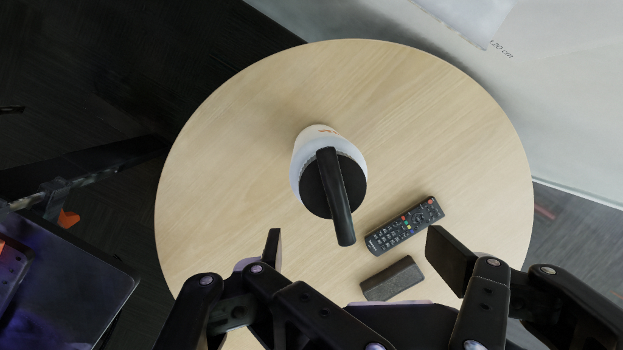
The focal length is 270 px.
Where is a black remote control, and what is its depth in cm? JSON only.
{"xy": [389, 239], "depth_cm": 51.8}
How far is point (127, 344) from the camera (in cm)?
139.3
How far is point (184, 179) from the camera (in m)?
0.499
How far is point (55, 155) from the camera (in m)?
1.133
